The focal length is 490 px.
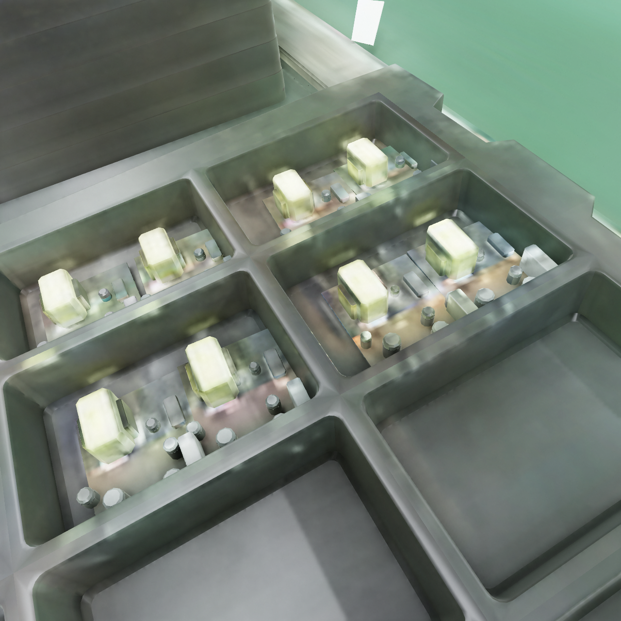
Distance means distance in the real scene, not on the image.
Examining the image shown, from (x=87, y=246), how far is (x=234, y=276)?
83 mm

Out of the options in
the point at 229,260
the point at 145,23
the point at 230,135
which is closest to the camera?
the point at 229,260

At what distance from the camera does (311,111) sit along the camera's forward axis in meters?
0.244

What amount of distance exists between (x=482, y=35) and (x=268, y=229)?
0.269 metres

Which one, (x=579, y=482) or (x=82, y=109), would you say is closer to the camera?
(x=579, y=482)

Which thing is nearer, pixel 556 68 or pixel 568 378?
pixel 568 378

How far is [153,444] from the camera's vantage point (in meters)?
0.165

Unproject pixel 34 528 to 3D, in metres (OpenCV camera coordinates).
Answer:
(-0.079, 0.062, 0.140)

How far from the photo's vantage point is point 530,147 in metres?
0.286

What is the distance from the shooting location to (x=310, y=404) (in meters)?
0.148

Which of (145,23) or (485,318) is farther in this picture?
(145,23)

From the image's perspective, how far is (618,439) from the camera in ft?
0.501

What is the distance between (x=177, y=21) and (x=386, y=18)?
0.661 feet

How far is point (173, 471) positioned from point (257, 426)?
0.099ft

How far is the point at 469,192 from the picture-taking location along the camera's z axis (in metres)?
0.209

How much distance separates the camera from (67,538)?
13.2 centimetres

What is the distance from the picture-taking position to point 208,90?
318mm

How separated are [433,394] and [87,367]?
0.125m

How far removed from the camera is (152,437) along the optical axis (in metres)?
0.167

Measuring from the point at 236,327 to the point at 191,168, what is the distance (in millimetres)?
82

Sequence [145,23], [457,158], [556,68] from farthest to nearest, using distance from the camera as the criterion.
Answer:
1. [556,68]
2. [145,23]
3. [457,158]

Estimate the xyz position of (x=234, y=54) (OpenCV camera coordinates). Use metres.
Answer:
(-0.048, -0.161, 0.309)

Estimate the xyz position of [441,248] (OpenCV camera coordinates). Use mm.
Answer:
(50, -24, 188)
